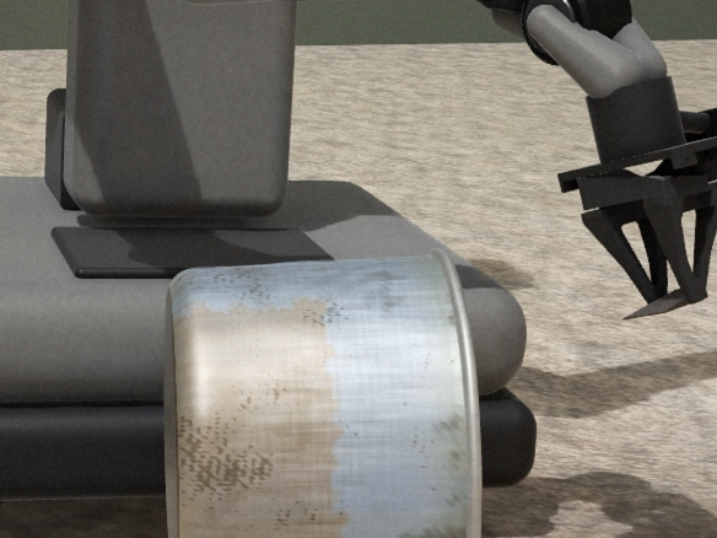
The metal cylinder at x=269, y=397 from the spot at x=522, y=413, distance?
roughly 36 cm
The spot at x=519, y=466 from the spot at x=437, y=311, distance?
roughly 31 cm
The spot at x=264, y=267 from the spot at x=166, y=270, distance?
roughly 18 cm
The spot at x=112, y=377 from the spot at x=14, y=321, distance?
roughly 8 cm
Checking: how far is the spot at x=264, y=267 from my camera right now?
roughly 127 cm
